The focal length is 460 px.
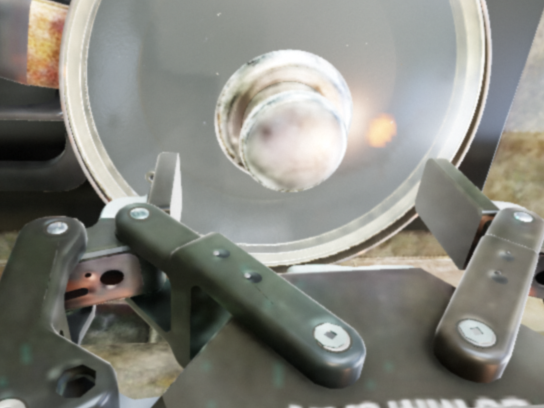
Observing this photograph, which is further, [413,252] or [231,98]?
[413,252]

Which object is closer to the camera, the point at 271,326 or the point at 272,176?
the point at 271,326

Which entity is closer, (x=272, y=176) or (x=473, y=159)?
(x=272, y=176)

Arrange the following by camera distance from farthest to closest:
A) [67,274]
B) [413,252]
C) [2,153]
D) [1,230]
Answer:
[413,252]
[1,230]
[2,153]
[67,274]

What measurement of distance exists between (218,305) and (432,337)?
45 mm

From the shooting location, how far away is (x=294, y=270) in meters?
0.103

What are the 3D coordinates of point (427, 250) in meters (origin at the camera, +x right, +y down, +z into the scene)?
(0.134, 0.040, 0.405)

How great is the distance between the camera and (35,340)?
7.5 centimetres

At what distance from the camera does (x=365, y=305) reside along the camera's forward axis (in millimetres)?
93

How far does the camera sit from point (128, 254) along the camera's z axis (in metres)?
0.108

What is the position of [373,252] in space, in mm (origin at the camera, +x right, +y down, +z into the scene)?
(87, 42, 400)

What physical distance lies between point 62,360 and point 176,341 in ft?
0.119

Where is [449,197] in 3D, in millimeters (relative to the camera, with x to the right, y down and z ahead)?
(56, -2, 149)

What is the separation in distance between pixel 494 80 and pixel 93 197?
29.9cm

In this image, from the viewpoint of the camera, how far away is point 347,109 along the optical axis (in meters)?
0.198

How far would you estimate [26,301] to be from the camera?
0.271ft

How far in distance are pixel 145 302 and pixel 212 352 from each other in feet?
0.142

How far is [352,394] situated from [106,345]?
185 millimetres

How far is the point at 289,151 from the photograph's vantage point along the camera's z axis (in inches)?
6.91

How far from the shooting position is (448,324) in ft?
0.272

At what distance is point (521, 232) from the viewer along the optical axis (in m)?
0.119

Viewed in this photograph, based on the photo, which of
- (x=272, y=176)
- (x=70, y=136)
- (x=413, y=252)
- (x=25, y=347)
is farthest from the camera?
(x=413, y=252)

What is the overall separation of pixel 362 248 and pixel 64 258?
19.6 centimetres
